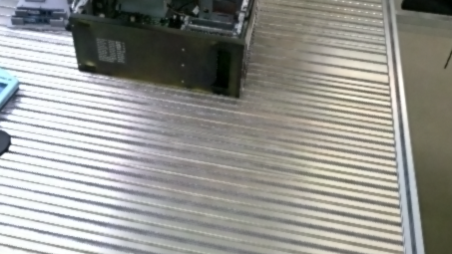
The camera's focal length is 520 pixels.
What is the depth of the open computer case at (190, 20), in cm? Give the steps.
Real span: about 43.1 cm
Endpoints: (79, 1), (255, 31)
Span in the image = sqrt((255 - 79)^2 + (31 - 1)^2) = 179 px
Distance = focal length * real span / span in the image = 520 * 43.1 / 179 = 125.2 cm
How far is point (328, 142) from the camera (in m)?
1.18
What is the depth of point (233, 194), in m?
1.08
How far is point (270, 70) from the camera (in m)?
1.35
